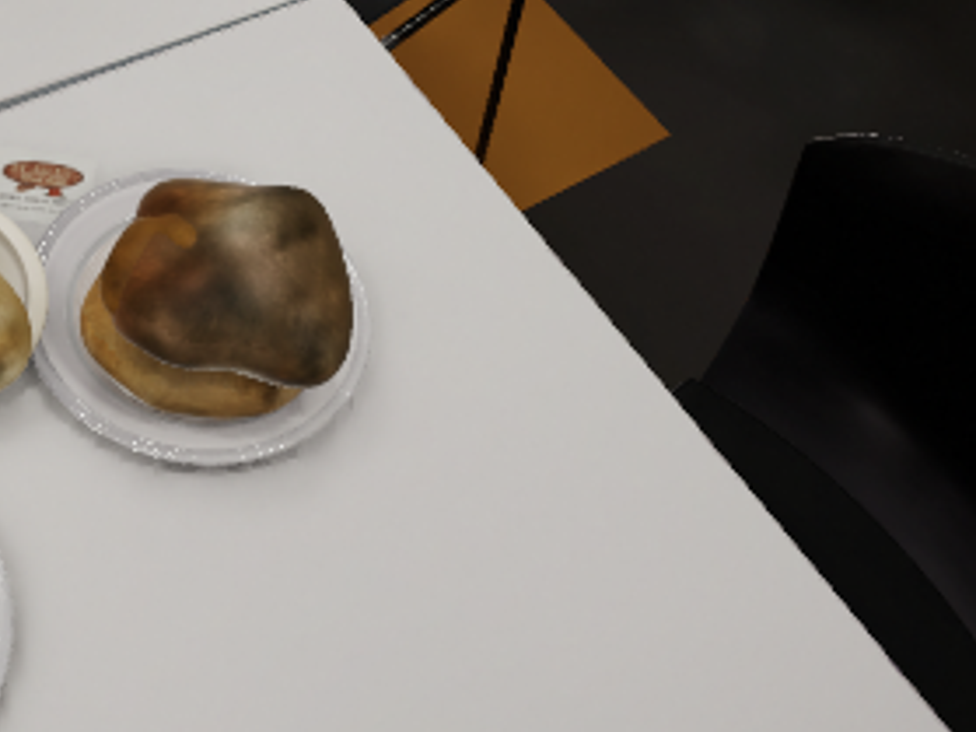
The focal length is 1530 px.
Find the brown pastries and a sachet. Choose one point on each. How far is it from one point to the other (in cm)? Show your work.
Brown pastries: pixel (208, 281), depth ≈ 73.4 cm
Sachet: pixel (50, 194), depth ≈ 85.7 cm
Difference across the image ≈ 11.1 cm
Depth difference = 85.7 − 73.4 = 12.3 cm
Total distance = √(difference across the image² + depth difference²) = √(11.1² + 12.3²) = 16.6 cm
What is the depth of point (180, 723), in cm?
70.8
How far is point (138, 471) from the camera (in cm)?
77.6
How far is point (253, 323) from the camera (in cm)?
73.2
